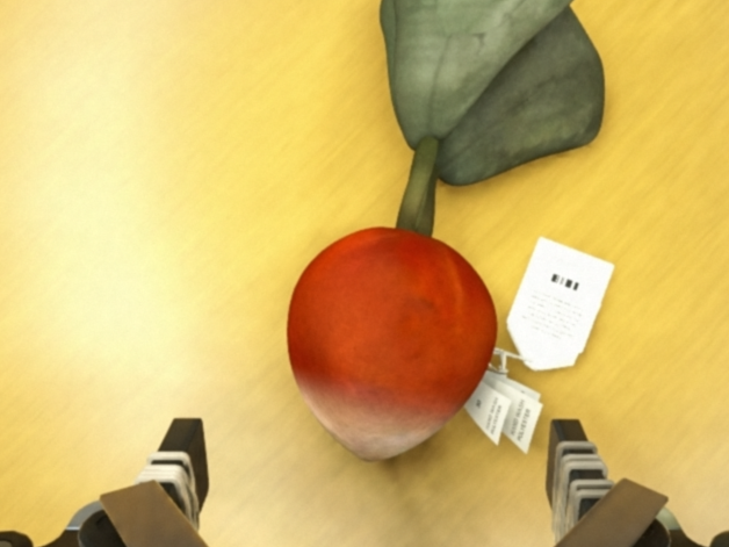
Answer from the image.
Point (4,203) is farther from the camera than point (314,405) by 0.07m.
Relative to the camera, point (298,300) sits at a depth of 0.26m.
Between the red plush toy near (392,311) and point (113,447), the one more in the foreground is the red plush toy near (392,311).
